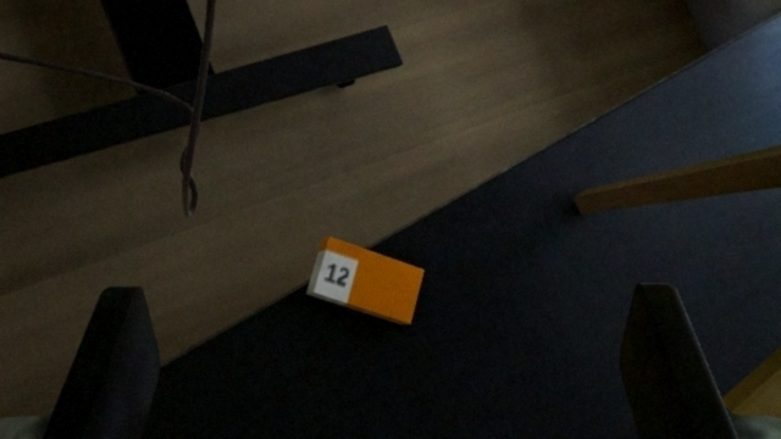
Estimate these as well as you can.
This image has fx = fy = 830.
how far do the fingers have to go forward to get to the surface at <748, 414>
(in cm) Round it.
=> Roughly 3 cm
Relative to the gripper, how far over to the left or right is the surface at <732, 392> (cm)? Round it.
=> Right 10 cm
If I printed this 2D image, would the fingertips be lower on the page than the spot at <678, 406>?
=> No
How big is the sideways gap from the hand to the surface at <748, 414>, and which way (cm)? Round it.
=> Right 10 cm
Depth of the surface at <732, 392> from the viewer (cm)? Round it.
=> Roughly 25 cm
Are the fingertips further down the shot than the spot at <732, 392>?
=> No
